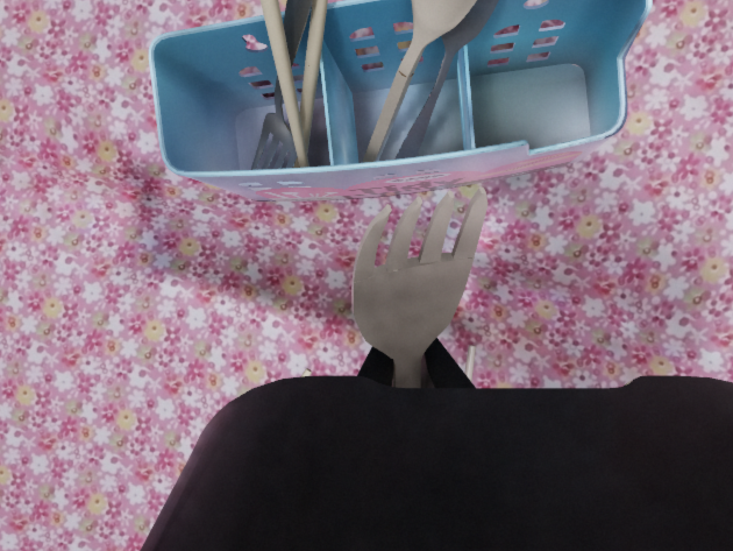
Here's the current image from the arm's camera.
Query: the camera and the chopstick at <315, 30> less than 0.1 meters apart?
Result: nope
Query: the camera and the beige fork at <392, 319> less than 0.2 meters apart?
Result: yep
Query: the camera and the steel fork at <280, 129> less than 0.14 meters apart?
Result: nope
